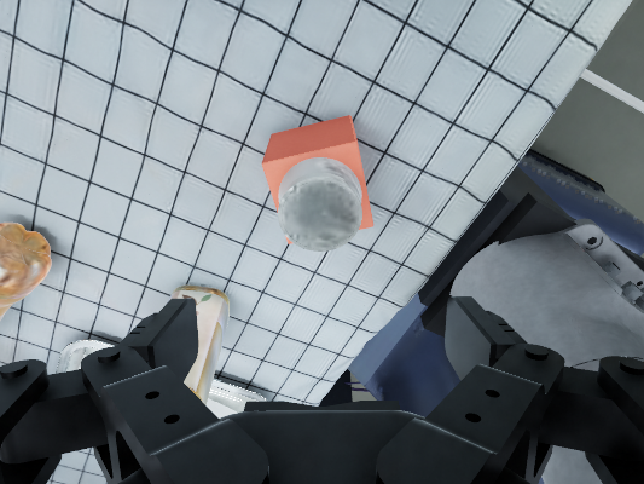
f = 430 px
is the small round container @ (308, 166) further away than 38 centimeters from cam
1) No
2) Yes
1
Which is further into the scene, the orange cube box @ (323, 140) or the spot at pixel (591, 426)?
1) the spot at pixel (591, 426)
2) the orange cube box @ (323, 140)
2
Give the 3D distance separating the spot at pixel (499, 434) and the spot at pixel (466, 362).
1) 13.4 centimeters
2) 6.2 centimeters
2
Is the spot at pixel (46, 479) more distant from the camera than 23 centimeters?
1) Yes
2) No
2
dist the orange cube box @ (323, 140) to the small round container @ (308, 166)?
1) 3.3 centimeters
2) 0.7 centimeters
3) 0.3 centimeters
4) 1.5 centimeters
1
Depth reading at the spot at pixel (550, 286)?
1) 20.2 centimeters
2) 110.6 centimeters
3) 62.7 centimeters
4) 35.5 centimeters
4
